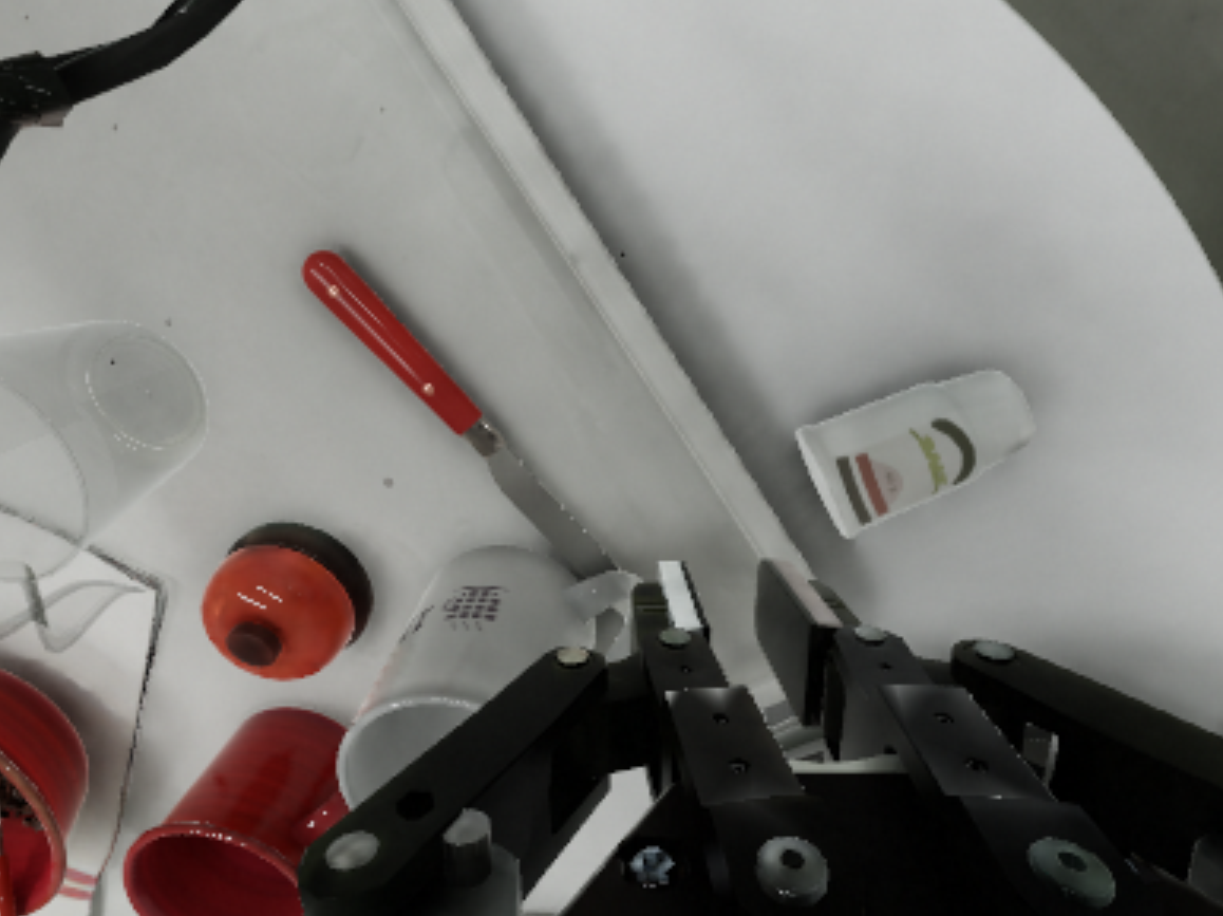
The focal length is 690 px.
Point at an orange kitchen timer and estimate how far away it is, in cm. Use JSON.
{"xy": [274, 610], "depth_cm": 28.5}
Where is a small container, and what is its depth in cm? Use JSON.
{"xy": [891, 454], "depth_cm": 23.3}
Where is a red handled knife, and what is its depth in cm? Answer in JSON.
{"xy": [394, 347], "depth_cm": 26.2}
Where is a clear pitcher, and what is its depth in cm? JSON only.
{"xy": [74, 445], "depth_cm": 21.0}
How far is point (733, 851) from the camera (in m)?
0.067
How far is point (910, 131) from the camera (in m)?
0.228
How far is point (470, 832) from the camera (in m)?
0.080
